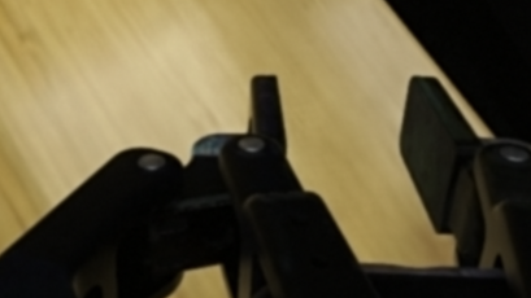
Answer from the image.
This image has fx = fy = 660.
[INFO] TCP correction for the spot at pixel (431, 257): right 4.7 cm / down 7.8 cm
[INFO] end effector to the spot at pixel (431, 257) axial: 4.0 cm
